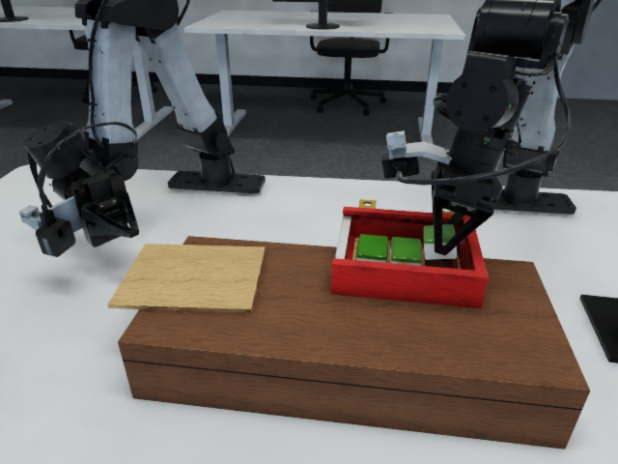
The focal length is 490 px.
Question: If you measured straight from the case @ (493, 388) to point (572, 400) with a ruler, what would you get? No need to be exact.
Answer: 8 centimetres

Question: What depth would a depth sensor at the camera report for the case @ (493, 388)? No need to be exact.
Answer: 49 centimetres

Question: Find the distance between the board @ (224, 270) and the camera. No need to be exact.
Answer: 63 centimetres

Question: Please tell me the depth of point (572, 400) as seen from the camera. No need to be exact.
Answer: 48 centimetres

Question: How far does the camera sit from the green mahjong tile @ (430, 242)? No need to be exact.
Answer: 59 centimetres

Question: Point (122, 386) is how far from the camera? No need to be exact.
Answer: 59 centimetres

